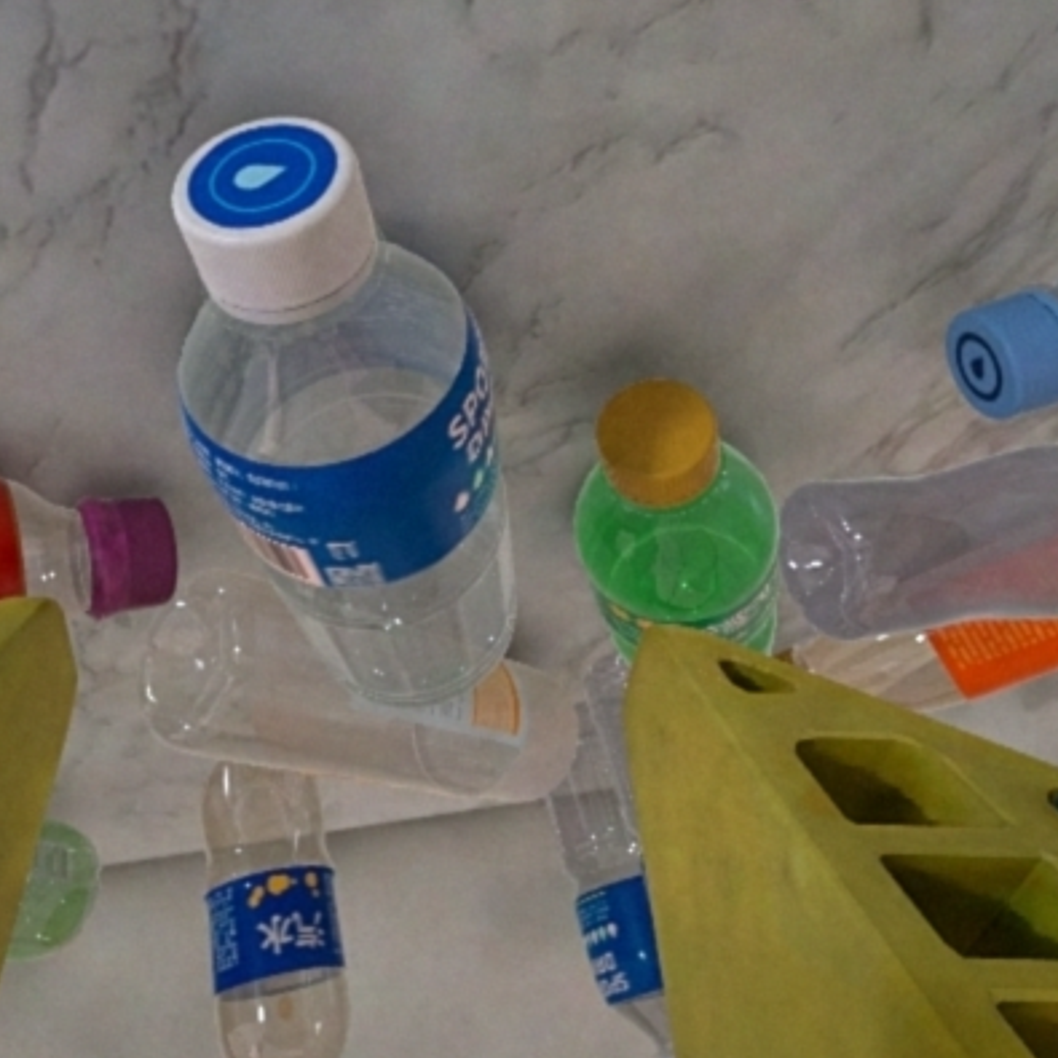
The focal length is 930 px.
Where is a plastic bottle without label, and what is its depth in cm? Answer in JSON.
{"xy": [855, 585], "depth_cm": 30.4}
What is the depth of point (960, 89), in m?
0.206
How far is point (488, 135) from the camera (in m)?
0.190
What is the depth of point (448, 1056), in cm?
58.3
